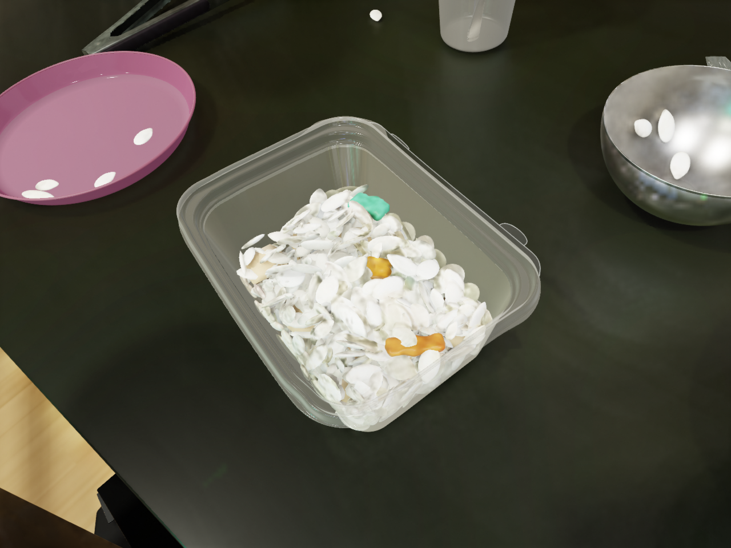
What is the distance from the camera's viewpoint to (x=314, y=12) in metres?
0.569

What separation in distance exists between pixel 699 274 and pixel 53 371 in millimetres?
399

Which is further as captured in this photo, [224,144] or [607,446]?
[224,144]

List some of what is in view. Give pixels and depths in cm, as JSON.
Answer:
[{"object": "clear plastic container", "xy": [244, 197], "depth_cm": 34.7}, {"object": "orange bone-shaped sweet", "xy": [425, 342], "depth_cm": 29.7}, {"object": "purple plate", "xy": [101, 114], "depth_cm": 48.7}]

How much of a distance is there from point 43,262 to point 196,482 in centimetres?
20.7

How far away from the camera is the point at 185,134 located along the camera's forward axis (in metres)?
0.470

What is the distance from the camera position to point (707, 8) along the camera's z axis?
0.518 meters

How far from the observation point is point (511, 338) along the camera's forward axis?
33.3 centimetres

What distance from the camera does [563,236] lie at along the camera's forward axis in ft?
1.231

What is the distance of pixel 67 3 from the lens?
0.623 m

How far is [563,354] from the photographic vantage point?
324 mm

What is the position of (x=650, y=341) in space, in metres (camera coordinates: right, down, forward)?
(0.163, 0.039, 0.325)

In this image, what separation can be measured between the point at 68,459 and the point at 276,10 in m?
0.926

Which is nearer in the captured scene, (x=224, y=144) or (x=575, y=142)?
(x=575, y=142)

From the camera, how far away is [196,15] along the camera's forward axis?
56.2cm

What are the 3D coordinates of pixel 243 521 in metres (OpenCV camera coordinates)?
(-0.061, 0.124, 0.284)

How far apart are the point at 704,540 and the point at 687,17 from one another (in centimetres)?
45.5

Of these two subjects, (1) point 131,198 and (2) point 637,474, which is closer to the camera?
(2) point 637,474
